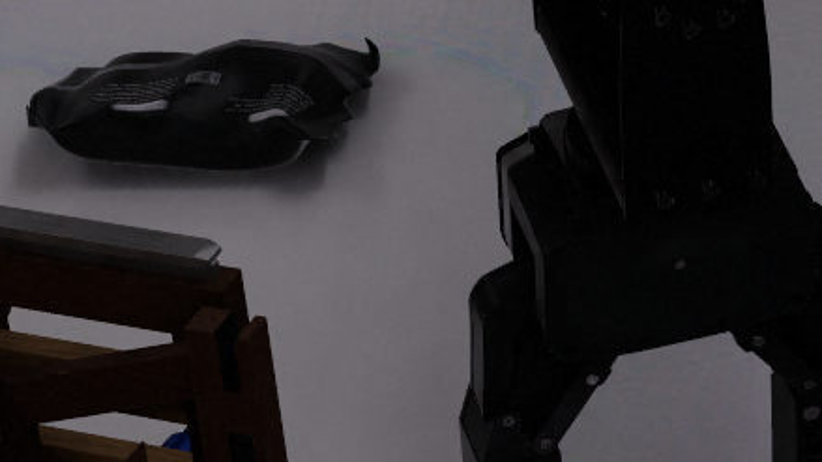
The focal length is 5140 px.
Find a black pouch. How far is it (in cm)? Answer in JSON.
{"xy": [206, 126], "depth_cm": 188.0}
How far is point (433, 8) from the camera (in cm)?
197.0
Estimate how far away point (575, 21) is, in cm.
144.6
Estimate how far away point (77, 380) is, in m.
1.451
